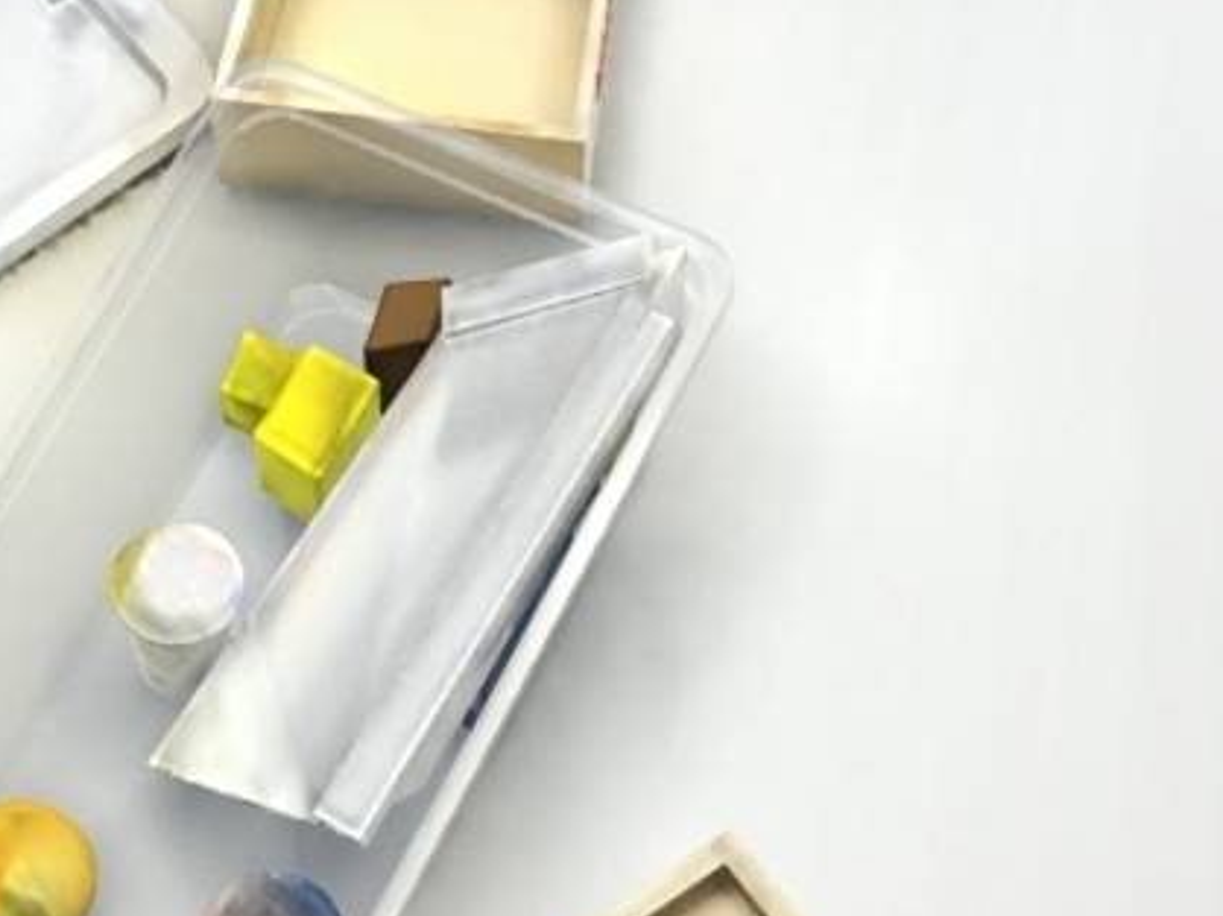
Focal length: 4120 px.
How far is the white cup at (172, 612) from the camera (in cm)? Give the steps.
Actual span ≈ 4.2 cm
Endpoints: (129, 633), (242, 579)
Apparent span = √((242 - 129)² + (633 - 579)²) = 125 px
Depth = focal length · actual span / apparent span = 4120 · 4.2 / 125 = 138.4 cm
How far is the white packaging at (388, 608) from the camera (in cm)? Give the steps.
Actual span ≈ 22.0 cm
Endpoints: (263, 810), (617, 240)
Apparent span = √((617 - 263)² + (810 - 240)²) = 671 px
Depth = focal length · actual span / apparent span = 4120 · 22.0 / 671 = 135.1 cm
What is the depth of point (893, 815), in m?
1.415
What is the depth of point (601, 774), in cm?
142.3
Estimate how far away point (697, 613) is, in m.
1.449
